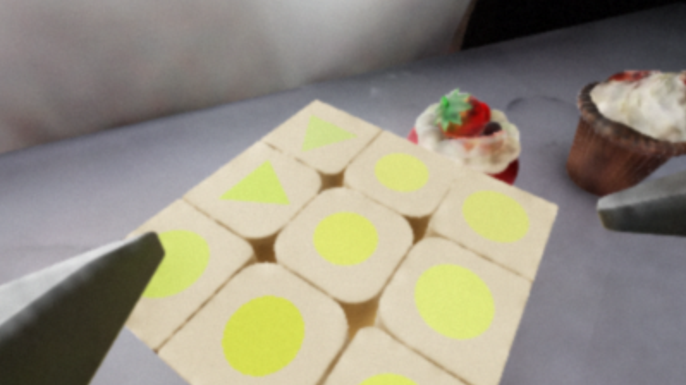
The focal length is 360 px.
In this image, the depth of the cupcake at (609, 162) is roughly 7.9 inches.
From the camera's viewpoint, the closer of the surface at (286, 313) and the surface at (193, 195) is the surface at (286, 313).
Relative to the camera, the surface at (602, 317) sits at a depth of 6.6 inches.
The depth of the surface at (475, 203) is 3.9 inches.
